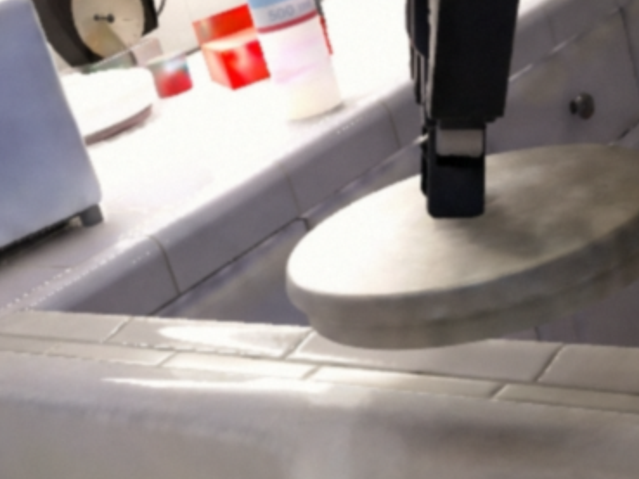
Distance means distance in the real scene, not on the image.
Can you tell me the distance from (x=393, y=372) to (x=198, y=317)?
419 mm

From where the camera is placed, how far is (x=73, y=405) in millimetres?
689

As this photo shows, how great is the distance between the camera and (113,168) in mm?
1227

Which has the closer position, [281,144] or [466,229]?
[466,229]

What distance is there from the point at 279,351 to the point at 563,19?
84.9cm

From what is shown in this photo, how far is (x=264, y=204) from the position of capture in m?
1.020

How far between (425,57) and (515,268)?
0.286 ft

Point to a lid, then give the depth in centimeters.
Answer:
(574, 237), 42.3 centimeters

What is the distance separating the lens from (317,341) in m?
0.646

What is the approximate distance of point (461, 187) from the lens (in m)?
0.463

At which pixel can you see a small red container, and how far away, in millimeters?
(172, 83), 1521 millimeters

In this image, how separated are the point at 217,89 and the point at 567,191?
3.464ft

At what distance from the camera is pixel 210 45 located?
150.2cm

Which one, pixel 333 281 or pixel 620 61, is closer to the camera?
pixel 333 281

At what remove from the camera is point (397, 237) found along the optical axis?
18.52 inches

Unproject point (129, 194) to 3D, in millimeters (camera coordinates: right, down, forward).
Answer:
(-176, -42, 1100)

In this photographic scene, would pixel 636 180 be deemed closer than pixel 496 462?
Yes

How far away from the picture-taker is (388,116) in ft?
3.759

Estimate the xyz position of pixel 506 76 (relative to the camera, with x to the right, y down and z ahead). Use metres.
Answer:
(0.064, -0.056, 0.416)
